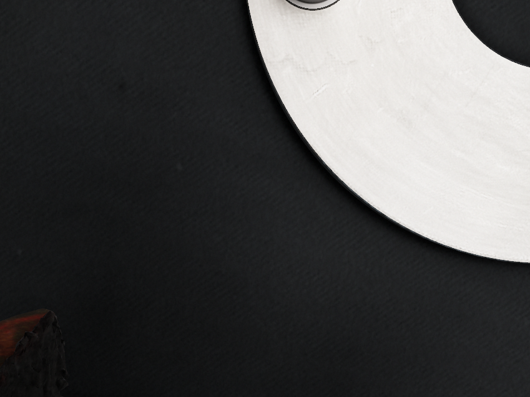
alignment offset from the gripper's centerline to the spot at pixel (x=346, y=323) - Right by 0.9 cm; down by 3.5 cm.
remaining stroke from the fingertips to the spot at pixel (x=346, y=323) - 6.8 cm.
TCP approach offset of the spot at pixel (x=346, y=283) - 7.1 cm.
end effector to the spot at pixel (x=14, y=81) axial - 8.6 cm.
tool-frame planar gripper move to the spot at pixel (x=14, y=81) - Left by 6.7 cm; up by 1.8 cm.
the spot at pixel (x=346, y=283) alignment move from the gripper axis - Right by 0.9 cm; down by 2.6 cm.
